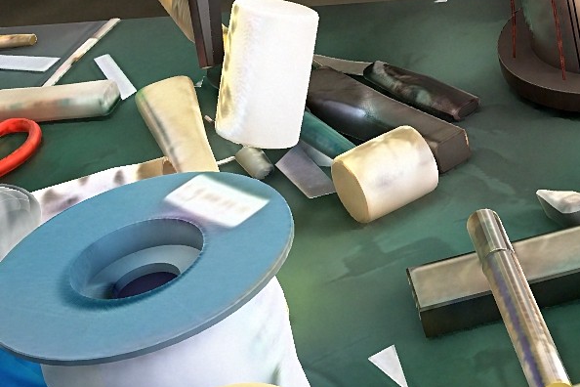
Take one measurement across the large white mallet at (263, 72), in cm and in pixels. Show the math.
Physical span ≈ 5.3 cm
Edges: (222, 66), (309, 79)
Span in the image = √((309 - 222)² + (79 - 66)²) = 88 px
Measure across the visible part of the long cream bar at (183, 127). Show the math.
Physical span ≈ 3.8 cm
Edges: (153, 136), (203, 122)
Span in the image = √((203 - 153)² + (136 - 122)²) = 52 px
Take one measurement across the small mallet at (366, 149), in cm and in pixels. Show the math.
Physical span ≈ 5.5 cm
Edges: (331, 173), (400, 126)
Span in the image = √((400 - 331)² + (173 - 126)²) = 83 px
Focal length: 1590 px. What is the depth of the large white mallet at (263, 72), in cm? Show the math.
Distance from the camera = focal length × physical span / span in the image = 1590 × 5.3 / 88 = 95.8 cm
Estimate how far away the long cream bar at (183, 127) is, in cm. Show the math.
Distance from the camera = focal length × physical span / span in the image = 1590 × 3.8 / 52 = 116.2 cm
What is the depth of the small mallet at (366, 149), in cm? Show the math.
Distance from the camera = focal length × physical span / span in the image = 1590 × 5.5 / 83 = 105.4 cm
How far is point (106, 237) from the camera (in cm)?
81.9
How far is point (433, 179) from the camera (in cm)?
102.4
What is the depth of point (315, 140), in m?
1.094
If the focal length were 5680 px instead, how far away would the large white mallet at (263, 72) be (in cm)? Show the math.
Distance from the camera = focal length × physical span / span in the image = 5680 × 5.3 / 88 = 342.1 cm
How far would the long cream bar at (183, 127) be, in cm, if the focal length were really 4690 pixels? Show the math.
Distance from the camera = focal length × physical span / span in the image = 4690 × 3.8 / 52 = 342.7 cm
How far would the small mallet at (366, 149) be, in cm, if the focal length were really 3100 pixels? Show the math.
Distance from the camera = focal length × physical span / span in the image = 3100 × 5.5 / 83 = 205.4 cm
